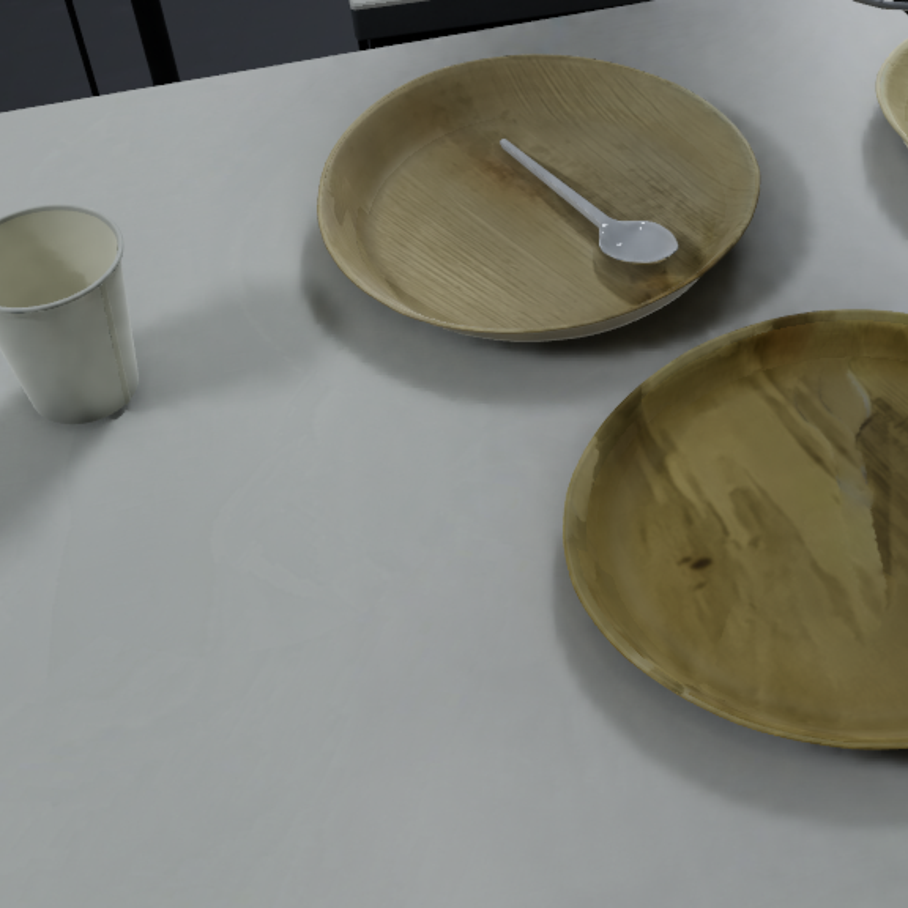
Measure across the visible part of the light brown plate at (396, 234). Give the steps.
True size: about 24.7 cm
Edge pixels: (317, 197), (758, 197)
Size in the image = 758 - 317 = 441 px
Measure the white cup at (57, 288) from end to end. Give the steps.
True size: about 10.9 cm
Edge pixels: (8, 213), (130, 400)
Size in the image = sqrt((130 - 8)^2 + (400 - 213)^2) = 223 px
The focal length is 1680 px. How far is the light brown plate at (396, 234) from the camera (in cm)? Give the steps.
Distance = focal length * true size / size in the image = 1680 * 24.7 / 441 = 94.1 cm
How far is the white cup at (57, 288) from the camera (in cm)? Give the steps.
Distance = focal length * true size / size in the image = 1680 * 10.9 / 223 = 82.1 cm
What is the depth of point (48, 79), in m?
2.404
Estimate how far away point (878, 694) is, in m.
0.728
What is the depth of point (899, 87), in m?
1.024
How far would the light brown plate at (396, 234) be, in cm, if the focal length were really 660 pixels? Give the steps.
Distance = focal length * true size / size in the image = 660 * 24.7 / 441 = 37.0 cm
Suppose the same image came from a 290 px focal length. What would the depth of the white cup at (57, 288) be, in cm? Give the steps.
Distance = focal length * true size / size in the image = 290 * 10.9 / 223 = 14.2 cm
